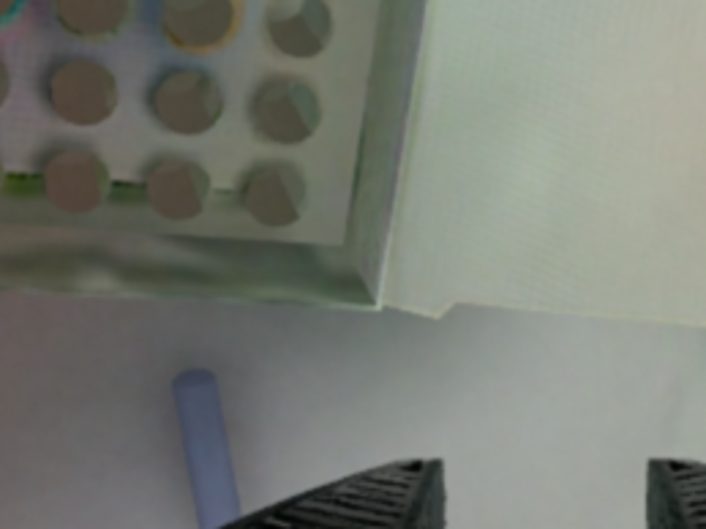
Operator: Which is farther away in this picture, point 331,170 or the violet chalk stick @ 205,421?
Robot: The violet chalk stick @ 205,421.
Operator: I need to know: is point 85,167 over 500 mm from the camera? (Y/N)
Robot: N.
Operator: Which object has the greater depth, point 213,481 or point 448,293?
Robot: Point 213,481.
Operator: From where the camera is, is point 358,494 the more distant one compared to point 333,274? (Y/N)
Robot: N.
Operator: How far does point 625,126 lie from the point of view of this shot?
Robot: Around 193 mm.
